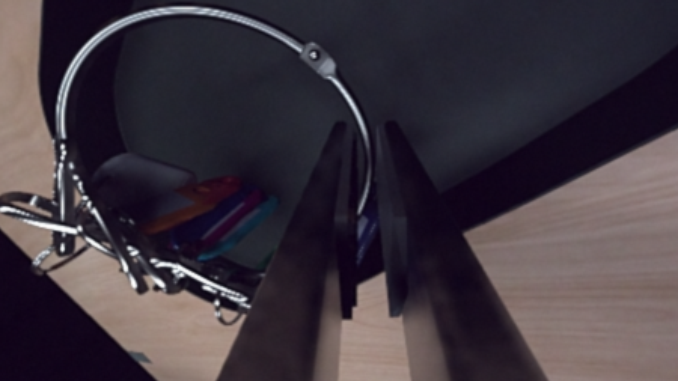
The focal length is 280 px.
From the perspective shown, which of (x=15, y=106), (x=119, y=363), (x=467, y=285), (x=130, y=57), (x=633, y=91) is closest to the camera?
(x=467, y=285)

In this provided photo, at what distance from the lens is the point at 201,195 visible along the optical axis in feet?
0.423

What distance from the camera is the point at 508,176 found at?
8.5cm

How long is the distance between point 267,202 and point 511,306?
0.424 ft

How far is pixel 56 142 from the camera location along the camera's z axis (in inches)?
3.41

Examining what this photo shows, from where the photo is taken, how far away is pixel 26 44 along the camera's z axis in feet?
0.562

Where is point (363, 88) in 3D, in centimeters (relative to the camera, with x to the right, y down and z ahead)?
(1.1, -4.0, 10.3)

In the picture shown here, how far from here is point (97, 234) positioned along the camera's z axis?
0.092 meters

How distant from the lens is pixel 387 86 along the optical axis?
99 mm

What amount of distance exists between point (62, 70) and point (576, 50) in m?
0.197

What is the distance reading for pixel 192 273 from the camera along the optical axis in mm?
98

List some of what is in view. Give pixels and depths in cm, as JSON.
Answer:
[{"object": "large silver key ring", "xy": [131, 190], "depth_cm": 10.8}]

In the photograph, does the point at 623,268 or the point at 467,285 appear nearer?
the point at 467,285

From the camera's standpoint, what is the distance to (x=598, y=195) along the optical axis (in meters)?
0.090

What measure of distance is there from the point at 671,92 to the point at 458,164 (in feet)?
0.192

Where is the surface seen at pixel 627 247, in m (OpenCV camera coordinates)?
(0.111, 0.021, 0.095)

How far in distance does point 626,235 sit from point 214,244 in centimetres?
15.6
